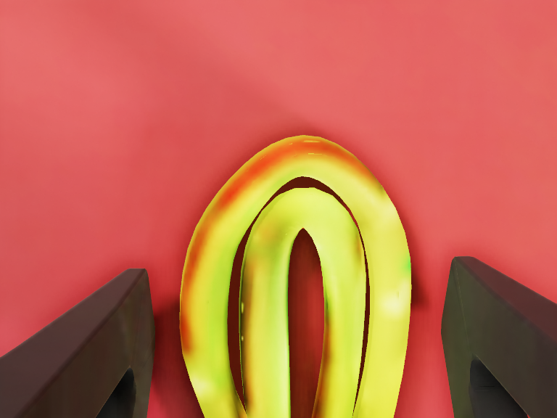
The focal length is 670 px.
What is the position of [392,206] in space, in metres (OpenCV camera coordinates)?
(0.016, 0.000, 0.096)

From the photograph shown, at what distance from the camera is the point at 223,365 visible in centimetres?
9.7

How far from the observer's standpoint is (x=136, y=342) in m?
0.09

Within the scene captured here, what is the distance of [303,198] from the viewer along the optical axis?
0.304ft

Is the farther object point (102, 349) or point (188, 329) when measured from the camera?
point (188, 329)

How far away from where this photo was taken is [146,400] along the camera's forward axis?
0.10 m

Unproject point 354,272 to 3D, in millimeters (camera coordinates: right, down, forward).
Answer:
(11, 9, 94)

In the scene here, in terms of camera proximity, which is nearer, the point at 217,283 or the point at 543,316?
the point at 543,316

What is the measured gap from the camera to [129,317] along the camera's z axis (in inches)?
3.35

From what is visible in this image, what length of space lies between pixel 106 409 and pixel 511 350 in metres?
0.05

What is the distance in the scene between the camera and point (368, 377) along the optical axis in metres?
0.10

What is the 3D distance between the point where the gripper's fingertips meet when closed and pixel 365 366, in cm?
1.5

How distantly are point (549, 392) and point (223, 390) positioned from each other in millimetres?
48

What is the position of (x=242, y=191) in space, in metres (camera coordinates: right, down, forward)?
(-0.005, -0.002, 0.092)

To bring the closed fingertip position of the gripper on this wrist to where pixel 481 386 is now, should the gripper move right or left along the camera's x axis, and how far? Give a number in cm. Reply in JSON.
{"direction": "right", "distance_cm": 2.3}

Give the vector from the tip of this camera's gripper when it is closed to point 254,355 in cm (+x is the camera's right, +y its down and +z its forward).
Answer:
(-0.6, 0.8, -0.3)

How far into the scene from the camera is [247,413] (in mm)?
98

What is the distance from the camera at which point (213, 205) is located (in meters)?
0.09

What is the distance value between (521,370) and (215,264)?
0.04 m

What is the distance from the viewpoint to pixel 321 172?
3.72 inches

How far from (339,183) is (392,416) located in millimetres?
36

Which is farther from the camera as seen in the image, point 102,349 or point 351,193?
point 351,193
